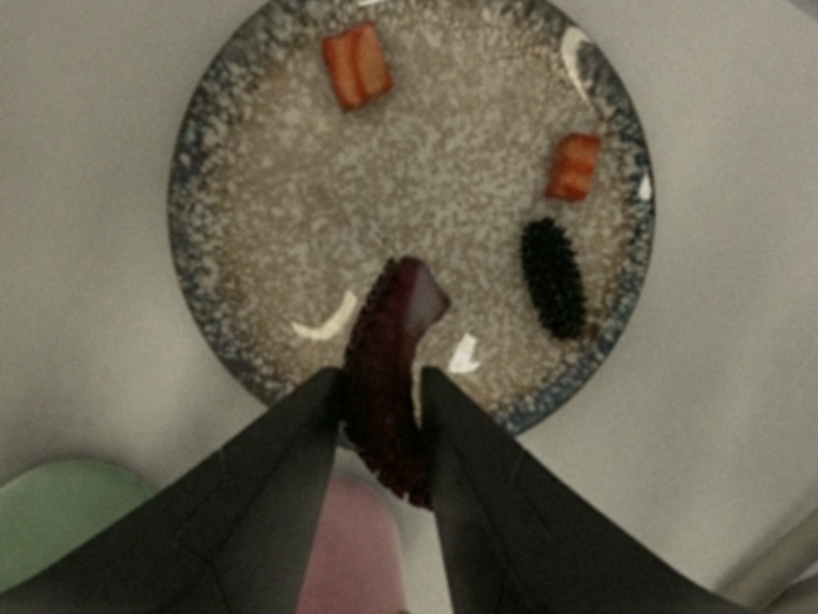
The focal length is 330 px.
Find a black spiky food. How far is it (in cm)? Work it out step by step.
Pixel: (568, 294)
Opposite edges: (537, 220), (571, 340)
Size in the image = sqrt((571 - 537)**2 + (340 - 220)**2) = 125 px
Actual size ~ 7.5 cm
Distance = focal length * actual size / size in the image = 330 * 7.5 / 125 = 19.8 cm
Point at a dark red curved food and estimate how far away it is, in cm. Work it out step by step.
Pixel: (384, 431)
Opposite edges: (382, 487), (403, 255)
Size in the image = sqrt((403 - 382)**2 + (487 - 255)**2) = 233 px
Actual size ~ 5.5 cm
Distance = focal length * actual size / size in the image = 330 * 5.5 / 233 = 7.8 cm
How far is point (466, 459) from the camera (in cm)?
4.7
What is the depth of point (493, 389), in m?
0.213
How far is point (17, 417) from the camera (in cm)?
19.7
